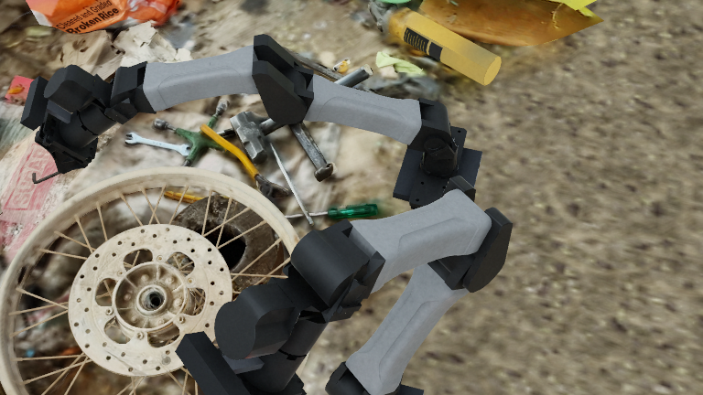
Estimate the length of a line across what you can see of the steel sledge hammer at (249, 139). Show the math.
Actual size ~ 10.5 cm
Endpoints: (237, 114), (261, 162)
Size in pixels = sqrt((261 - 237)**2 + (162 - 114)**2) = 54 px
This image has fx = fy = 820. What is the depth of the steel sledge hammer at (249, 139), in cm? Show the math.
Depth = focal length * actual size / size in pixels = 820 * 10.5 / 54 = 159.4 cm
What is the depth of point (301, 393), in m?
0.90
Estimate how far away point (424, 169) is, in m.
1.49
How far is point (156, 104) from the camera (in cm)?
130.8
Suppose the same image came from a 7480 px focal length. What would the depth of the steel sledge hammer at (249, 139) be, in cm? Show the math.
Depth = focal length * actual size / size in pixels = 7480 * 10.5 / 54 = 1454.4 cm
